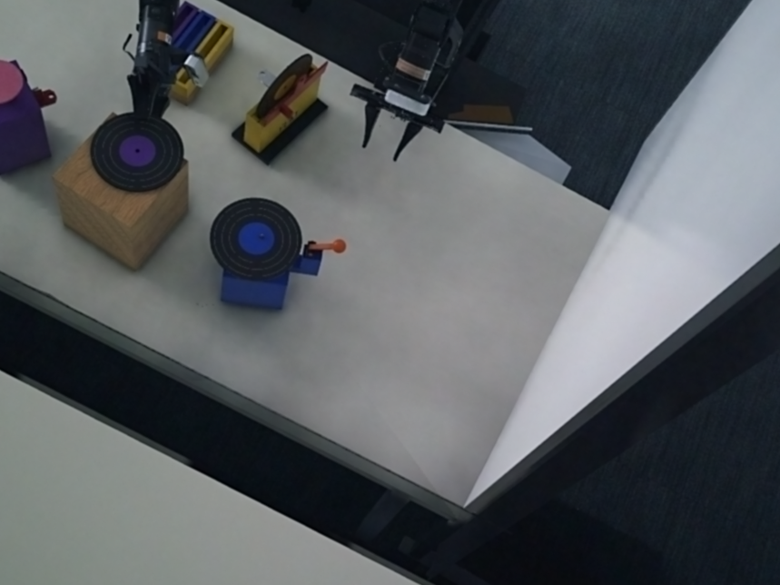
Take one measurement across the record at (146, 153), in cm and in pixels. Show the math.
Actual size ≈ 14.9 cm
Edge pixels: (90, 147), (183, 157)
Size in the image = √((183 - 90)² + (157 - 147)²) = 94 px
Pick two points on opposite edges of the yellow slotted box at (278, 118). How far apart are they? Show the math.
Actual size ≈ 19.0 cm
Edge pixels: (247, 148), (320, 79)
Size in the image = √((320 - 247)² + (148 - 79)²) = 100 px
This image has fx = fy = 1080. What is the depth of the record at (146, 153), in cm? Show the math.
Depth = focal length × actual size / size in the image = 1080 × 14.9 / 94 = 171.2 cm
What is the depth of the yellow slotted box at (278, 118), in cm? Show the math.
Depth = focal length × actual size / size in the image = 1080 × 19.0 / 100 = 205.2 cm
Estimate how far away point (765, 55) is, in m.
1.431
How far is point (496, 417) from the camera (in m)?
1.950
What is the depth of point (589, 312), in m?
1.694
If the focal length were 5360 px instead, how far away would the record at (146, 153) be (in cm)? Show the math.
Depth = focal length × actual size / size in the image = 5360 × 14.9 / 94 = 849.6 cm
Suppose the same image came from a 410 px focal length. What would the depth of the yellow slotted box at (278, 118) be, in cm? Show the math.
Depth = focal length × actual size / size in the image = 410 × 19.0 / 100 = 77.9 cm
